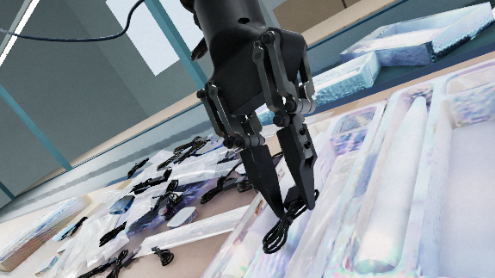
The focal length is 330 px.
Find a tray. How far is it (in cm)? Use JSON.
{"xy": [417, 41], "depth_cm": 49.4}
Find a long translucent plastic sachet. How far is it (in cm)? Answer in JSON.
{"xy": [191, 229], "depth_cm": 40.7}
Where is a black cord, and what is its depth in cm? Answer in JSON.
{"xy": [297, 201], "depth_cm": 24.1}
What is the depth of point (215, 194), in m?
0.478
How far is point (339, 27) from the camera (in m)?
1.116
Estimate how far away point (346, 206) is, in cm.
23.9
